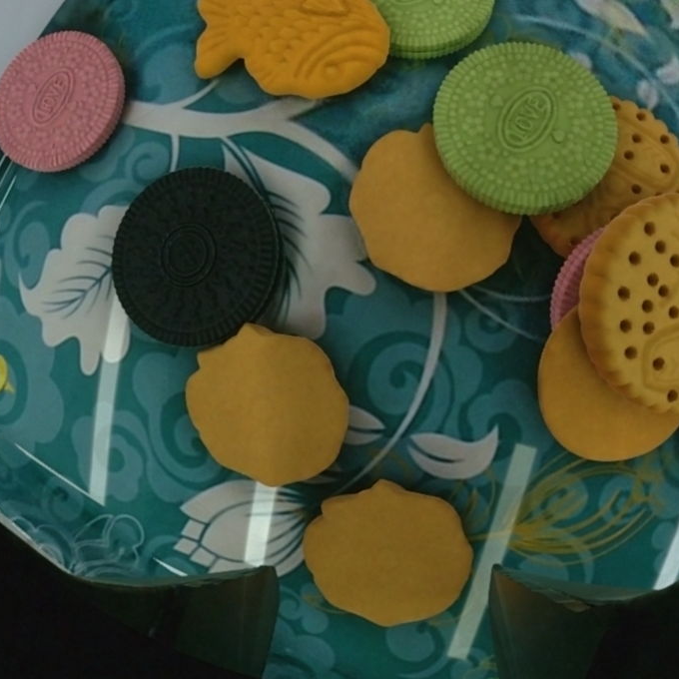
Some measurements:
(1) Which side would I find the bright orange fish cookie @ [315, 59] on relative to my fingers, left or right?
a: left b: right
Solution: a
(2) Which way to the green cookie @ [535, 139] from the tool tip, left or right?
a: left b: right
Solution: b
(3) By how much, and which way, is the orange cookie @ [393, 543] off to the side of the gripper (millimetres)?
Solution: 4 mm right
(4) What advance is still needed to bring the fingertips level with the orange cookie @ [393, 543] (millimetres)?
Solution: 8 mm
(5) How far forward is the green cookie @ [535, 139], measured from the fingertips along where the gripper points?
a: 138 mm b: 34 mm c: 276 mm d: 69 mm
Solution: b
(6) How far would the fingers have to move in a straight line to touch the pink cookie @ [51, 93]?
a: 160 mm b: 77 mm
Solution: a
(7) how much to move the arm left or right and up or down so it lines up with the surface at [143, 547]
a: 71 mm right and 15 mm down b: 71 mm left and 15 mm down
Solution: b
